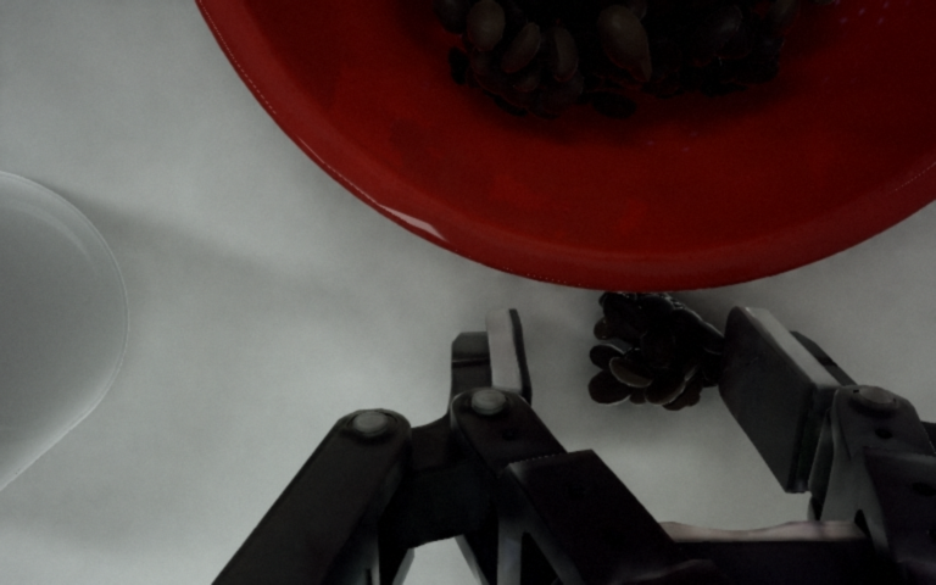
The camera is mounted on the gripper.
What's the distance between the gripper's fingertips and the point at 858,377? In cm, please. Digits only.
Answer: 6.9
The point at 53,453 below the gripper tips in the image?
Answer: yes
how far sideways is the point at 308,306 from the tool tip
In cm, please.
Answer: 7.1 to the left
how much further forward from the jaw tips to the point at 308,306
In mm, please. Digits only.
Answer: 21
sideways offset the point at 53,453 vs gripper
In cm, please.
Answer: 13.6 to the left
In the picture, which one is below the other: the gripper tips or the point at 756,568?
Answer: the point at 756,568
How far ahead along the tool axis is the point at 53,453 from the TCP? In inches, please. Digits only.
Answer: 0.5
